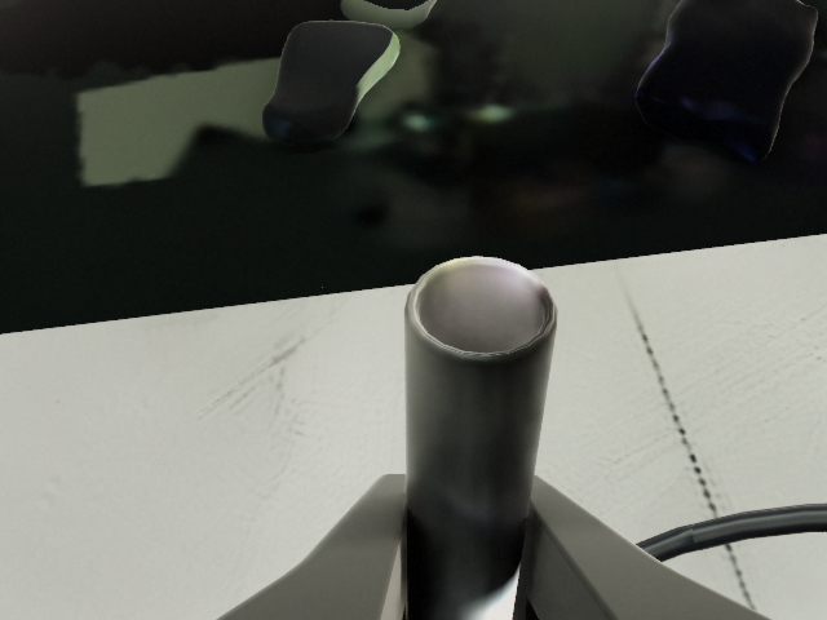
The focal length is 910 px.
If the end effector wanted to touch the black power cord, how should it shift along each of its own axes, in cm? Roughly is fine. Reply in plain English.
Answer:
Roughly 7cm to the right, 6cm down and 8cm forward.
